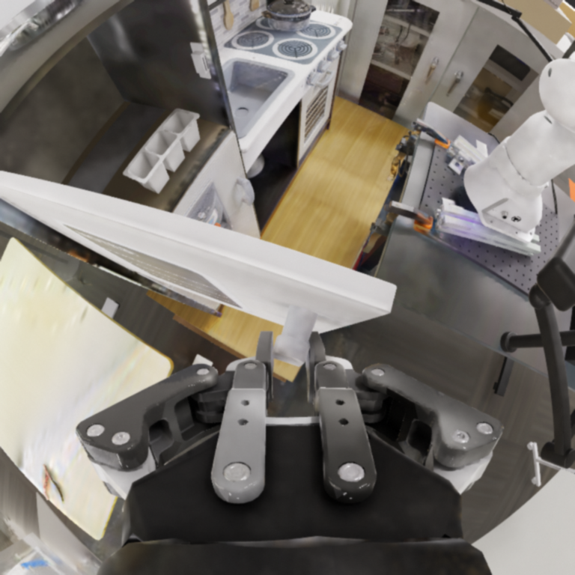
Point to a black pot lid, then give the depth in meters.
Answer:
[298,10], 0.517 meters

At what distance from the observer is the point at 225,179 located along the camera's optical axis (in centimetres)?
50.0

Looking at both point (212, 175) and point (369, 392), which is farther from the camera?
point (212, 175)

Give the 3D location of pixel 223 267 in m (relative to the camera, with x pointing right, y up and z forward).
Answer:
(-0.024, 0.007, 0.105)

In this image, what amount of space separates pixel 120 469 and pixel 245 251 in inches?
3.01

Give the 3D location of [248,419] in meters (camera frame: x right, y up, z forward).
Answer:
(-0.011, -0.036, 0.073)

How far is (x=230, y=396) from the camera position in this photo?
83 mm

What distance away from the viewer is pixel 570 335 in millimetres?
320

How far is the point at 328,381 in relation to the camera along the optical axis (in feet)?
0.32

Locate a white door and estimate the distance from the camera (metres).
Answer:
(340, 300), 0.091 metres

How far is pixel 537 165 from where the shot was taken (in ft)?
1.07

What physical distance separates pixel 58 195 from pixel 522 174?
1.979ft

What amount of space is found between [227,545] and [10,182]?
18.0 centimetres

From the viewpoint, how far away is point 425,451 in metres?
0.08

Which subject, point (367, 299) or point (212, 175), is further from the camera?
point (212, 175)

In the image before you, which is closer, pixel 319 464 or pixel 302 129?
pixel 319 464

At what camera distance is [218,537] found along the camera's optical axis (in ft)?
0.14

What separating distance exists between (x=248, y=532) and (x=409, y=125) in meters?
1.58

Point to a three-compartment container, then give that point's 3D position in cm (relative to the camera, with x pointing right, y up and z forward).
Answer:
[161,147], at (-19.6, 21.7, 38.4)

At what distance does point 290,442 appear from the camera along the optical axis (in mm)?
72
